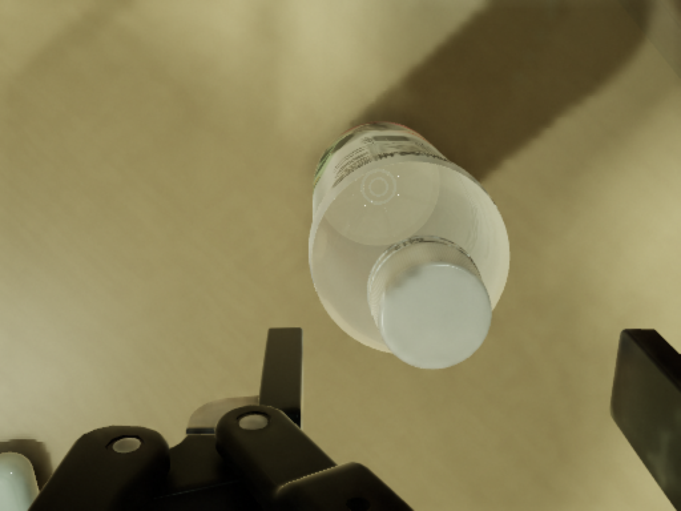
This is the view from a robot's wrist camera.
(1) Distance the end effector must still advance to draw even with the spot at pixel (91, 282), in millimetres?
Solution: 228
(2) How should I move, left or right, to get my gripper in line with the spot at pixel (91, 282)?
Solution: left
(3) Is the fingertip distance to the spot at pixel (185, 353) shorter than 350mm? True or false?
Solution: True.
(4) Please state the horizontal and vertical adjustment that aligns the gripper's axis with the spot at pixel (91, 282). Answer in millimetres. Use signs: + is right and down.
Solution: -153, +65
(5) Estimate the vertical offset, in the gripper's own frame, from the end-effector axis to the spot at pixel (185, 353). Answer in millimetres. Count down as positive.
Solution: +106
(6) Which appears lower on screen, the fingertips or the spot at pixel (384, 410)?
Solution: The spot at pixel (384, 410).
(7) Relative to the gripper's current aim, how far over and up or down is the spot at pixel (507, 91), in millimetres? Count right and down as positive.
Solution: +66, -34
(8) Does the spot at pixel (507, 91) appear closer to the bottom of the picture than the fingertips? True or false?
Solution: False.
